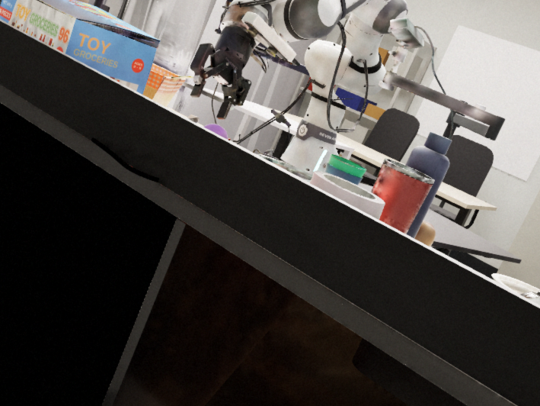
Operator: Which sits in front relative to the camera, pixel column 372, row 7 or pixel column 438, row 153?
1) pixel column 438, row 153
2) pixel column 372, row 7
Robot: 1
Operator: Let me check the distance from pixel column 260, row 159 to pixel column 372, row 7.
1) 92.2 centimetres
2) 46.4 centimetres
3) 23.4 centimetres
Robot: 1
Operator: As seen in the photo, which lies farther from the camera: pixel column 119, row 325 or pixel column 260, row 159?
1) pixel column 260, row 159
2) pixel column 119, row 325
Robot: 2
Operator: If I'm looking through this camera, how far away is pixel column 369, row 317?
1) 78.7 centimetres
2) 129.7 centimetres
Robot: 1
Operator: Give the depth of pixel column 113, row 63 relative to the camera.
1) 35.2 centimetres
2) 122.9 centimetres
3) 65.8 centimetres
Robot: 2
